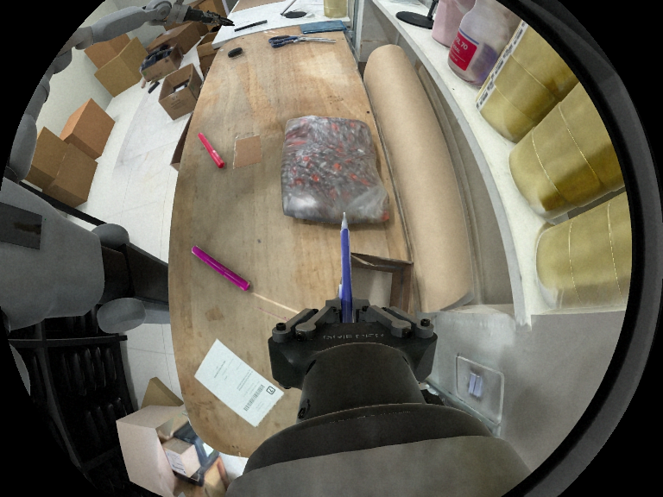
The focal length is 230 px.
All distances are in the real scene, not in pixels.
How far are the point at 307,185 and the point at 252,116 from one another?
26.9cm

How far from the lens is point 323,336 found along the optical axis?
121 mm

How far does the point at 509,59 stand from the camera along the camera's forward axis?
0.414 feet

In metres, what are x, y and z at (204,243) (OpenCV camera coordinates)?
(-0.240, -0.009, 0.392)

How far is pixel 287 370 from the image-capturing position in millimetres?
102

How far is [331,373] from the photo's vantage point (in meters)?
0.071

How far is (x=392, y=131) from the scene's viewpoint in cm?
41.5

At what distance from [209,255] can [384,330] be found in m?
0.355

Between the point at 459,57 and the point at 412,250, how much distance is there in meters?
0.335

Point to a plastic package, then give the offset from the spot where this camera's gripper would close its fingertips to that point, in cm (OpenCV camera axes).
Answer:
(347, 180), offset (1.2, -15.9, 13.1)

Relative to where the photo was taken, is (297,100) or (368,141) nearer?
(368,141)

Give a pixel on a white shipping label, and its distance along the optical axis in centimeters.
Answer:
(232, 374), 34.0 centimeters

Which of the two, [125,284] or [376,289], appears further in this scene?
[125,284]

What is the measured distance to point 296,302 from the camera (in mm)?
369

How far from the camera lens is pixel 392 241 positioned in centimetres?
39.0

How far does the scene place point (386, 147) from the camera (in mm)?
459

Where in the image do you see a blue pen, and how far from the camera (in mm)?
(344, 303), 213 mm

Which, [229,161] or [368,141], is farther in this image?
[229,161]

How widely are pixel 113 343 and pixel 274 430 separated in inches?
69.07

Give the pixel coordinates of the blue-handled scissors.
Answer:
(273, 40)

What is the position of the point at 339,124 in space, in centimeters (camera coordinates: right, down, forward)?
(1.5, -23.3, 39.3)
